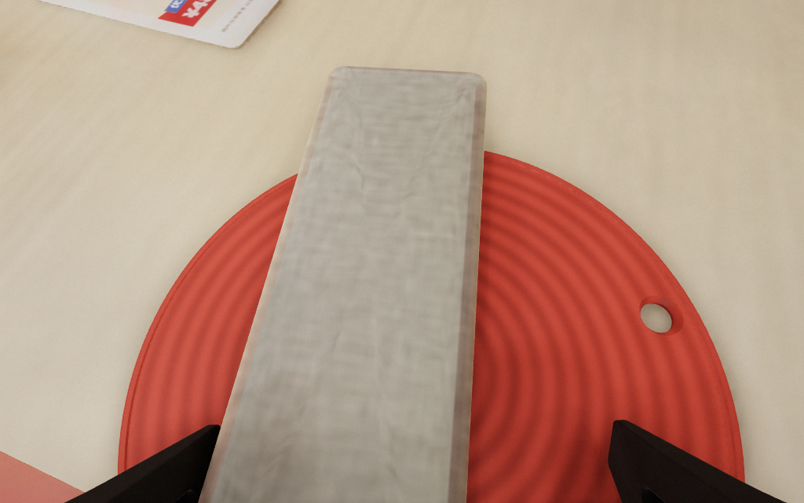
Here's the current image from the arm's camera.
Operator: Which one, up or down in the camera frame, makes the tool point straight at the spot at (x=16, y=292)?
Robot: up
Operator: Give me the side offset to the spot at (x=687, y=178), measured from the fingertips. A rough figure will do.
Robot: right 0.10 m
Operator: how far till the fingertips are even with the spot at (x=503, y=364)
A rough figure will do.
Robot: around 0.02 m
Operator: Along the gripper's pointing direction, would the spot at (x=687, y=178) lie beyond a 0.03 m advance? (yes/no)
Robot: yes
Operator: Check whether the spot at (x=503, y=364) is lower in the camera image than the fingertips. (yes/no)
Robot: no
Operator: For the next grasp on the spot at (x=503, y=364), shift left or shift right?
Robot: right
